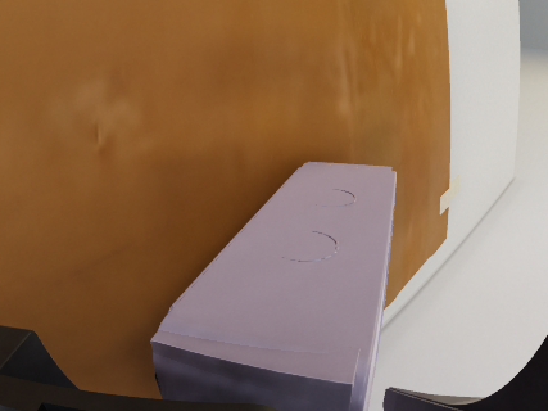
Prompt: Find the distance between the spot at pixel (229, 281) and the camera. Use mm.
Response: 105 mm

Prompt: Find the distance between the spot at pixel (335, 253) and the camera. Use mm.
Response: 119 mm

Prompt: Give the depth of the spot at pixel (21, 296) relative to the camera. Use mm.
Response: 134 mm

Prompt: Between the spot at pixel (221, 105) and the spot at pixel (81, 174), which is further from where the shot was taken?
Response: the spot at pixel (221, 105)

Prompt: how far away is the spot at pixel (261, 16) from the camera in this shot
Use mm.
Response: 174 mm

Prompt: How far does the camera sit from the spot at pixel (372, 312)? Use mm.
Response: 91 mm

Prompt: In the actual world, the spot at pixel (335, 253) is how far from the spot at pixel (221, 105)? Use mm.
Response: 93 mm

Prompt: dist the spot at pixel (372, 312) to the spot at pixel (81, 174)? Use mm.
Response: 118 mm

